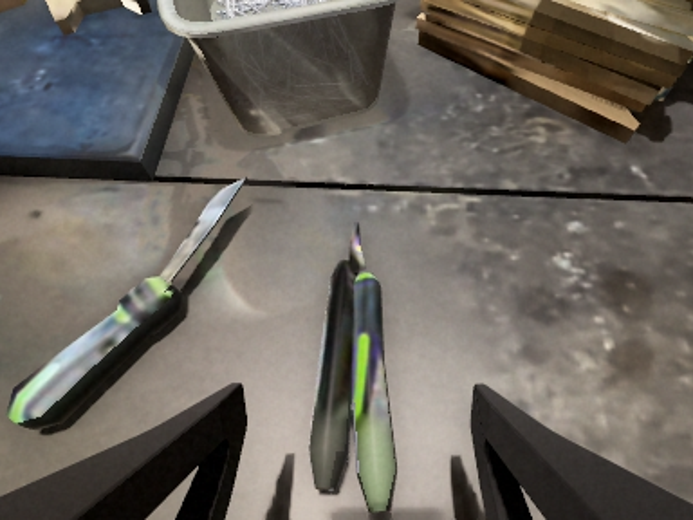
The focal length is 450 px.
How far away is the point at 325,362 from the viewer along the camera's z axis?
184 millimetres

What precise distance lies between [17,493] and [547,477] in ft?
0.253

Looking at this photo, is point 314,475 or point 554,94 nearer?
point 314,475

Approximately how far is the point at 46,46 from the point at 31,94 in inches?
1.84

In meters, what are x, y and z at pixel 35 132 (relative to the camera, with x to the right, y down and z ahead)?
(-0.171, -0.070, 0.261)

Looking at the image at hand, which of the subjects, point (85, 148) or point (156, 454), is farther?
point (85, 148)

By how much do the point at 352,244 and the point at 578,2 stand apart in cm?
18.2

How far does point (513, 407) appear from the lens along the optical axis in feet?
0.314

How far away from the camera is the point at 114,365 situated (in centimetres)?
20.0

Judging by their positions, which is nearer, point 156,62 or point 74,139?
point 74,139

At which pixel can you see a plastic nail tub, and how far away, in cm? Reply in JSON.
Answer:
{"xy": [269, 89], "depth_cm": 24.8}

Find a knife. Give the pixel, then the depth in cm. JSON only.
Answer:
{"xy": [44, 396], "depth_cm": 18.2}

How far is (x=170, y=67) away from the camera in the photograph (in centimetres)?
28.6

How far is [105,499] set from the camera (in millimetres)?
65

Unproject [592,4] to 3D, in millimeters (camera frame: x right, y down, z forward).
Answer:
(133, -137, 233)

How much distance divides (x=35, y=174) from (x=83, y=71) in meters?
0.072

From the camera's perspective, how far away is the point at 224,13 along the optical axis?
1.103ft

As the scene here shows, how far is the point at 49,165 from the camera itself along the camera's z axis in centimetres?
25.9

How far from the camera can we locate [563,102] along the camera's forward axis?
0.882 feet
